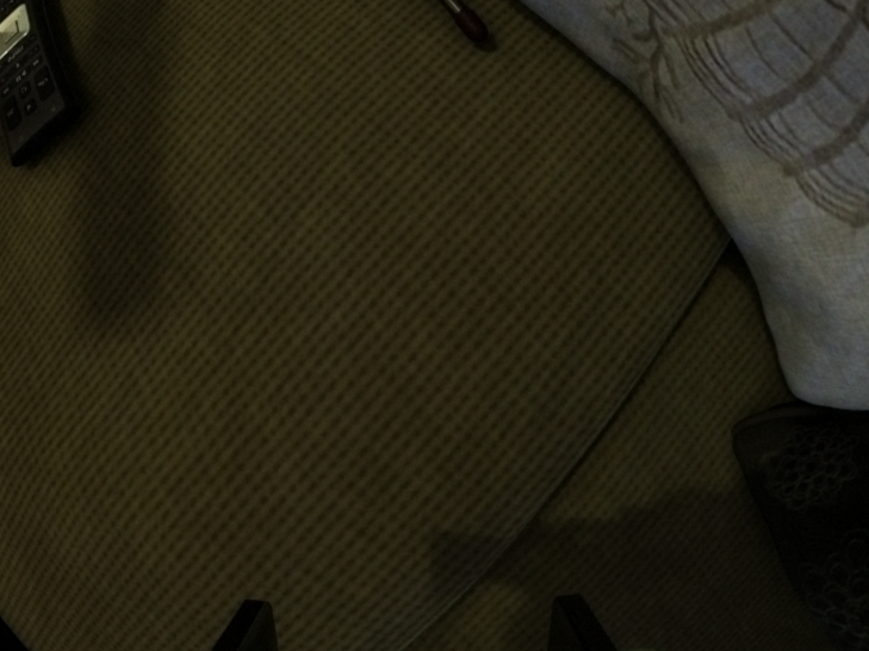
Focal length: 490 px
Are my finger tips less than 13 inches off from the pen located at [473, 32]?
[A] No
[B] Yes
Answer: B
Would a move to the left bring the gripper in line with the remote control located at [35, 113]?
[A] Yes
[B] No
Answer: A
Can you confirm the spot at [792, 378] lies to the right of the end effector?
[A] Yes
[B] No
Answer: A
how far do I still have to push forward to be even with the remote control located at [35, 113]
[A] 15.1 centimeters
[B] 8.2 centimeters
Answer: B
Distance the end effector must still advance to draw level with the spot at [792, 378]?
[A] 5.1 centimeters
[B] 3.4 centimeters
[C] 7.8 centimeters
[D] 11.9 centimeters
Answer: C
